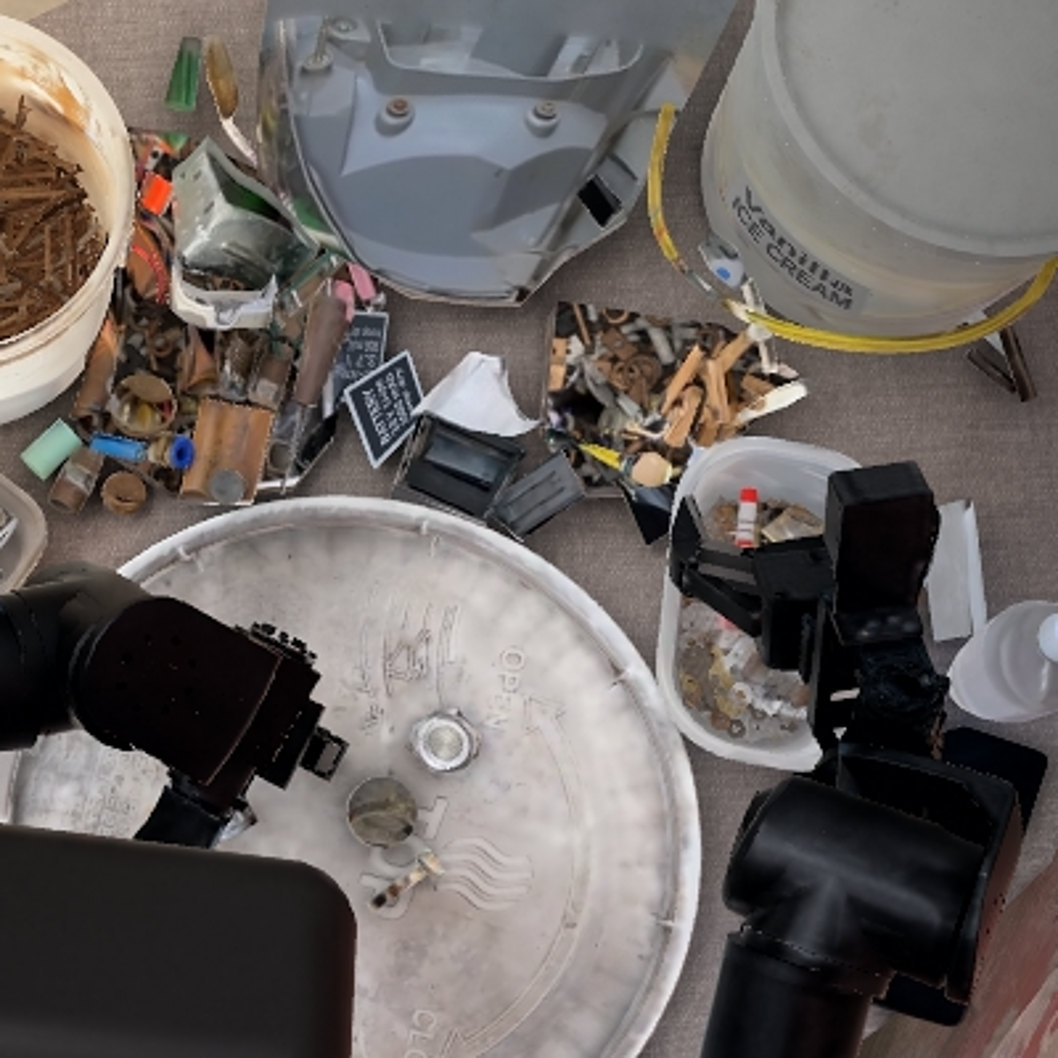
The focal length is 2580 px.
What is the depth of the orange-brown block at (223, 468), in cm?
166.9
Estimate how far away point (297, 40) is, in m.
1.61
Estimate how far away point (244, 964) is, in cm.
83.6
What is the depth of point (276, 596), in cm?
162.4
